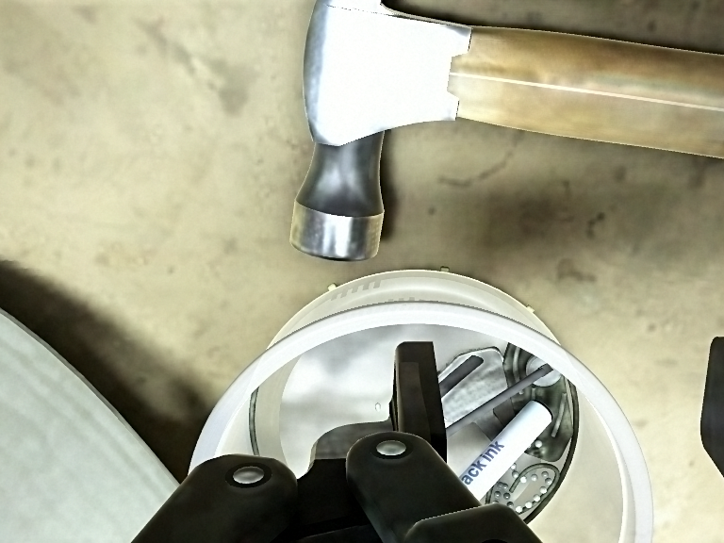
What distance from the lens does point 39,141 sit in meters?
0.25

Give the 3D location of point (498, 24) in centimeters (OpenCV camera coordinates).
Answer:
(3.6, -6.5, 23.9)

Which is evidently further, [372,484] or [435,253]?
[435,253]

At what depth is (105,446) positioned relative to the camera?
0.770ft

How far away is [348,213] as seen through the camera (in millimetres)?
232

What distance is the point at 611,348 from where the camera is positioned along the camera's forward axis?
268 mm

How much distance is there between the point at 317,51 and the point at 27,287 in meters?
0.11

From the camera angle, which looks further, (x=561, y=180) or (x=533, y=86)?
(x=561, y=180)

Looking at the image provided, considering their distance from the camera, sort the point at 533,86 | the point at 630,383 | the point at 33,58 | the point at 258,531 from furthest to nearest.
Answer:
the point at 630,383
the point at 33,58
the point at 533,86
the point at 258,531

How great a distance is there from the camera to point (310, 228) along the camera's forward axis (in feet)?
0.77

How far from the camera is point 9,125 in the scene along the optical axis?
25.1cm

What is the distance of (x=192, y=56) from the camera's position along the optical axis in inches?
9.60

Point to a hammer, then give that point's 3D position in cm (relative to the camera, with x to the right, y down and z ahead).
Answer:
(373, 93), at (0.3, -4.4, 22.4)

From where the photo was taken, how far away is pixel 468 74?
8.78 inches

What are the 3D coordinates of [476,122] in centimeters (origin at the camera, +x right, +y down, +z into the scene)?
(3.1, -4.1, 24.8)

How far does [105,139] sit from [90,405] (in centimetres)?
7.3

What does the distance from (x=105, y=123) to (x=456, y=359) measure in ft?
0.39
